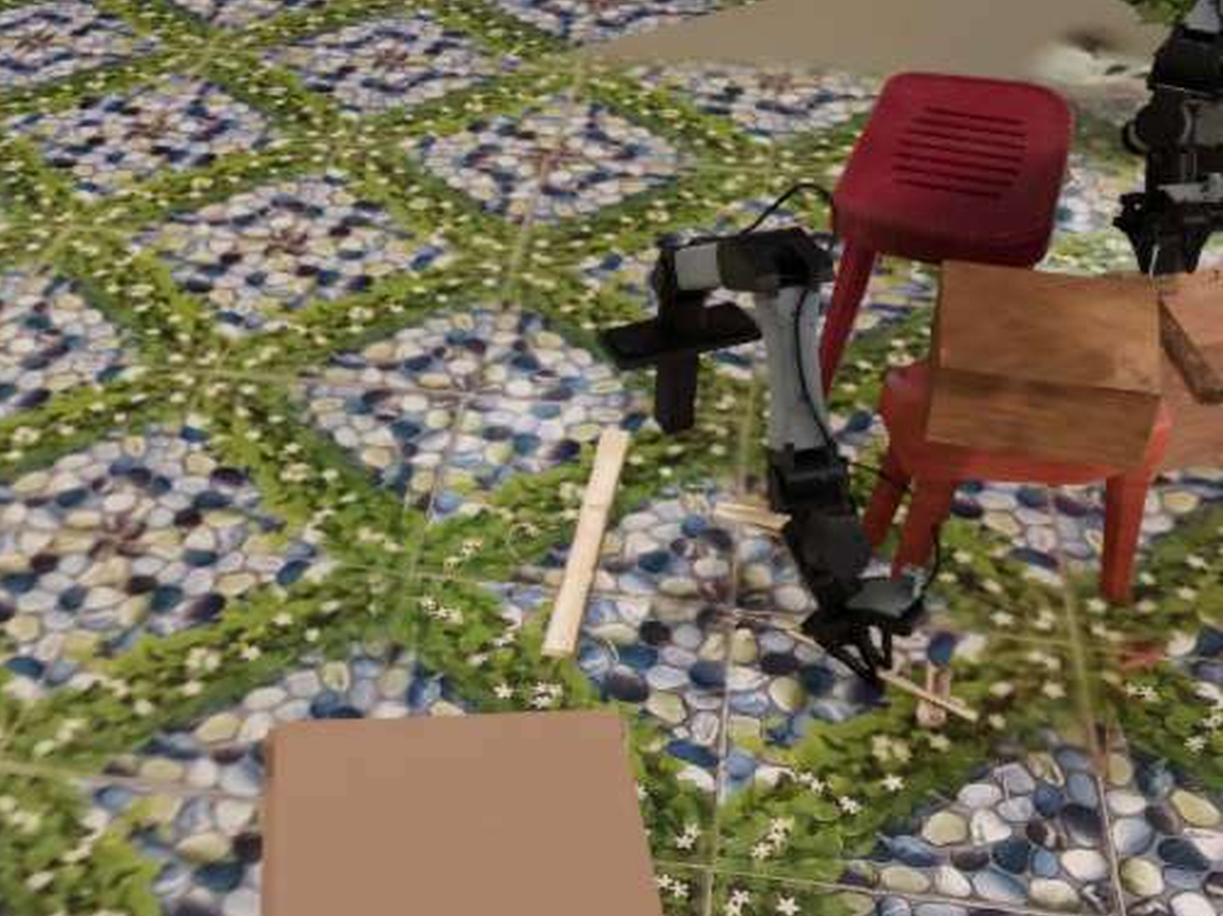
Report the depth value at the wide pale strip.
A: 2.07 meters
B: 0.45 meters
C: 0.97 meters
A
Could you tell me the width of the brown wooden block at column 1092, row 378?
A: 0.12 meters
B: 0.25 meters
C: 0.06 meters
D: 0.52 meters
B
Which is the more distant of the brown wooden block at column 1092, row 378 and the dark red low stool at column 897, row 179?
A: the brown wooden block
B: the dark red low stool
B
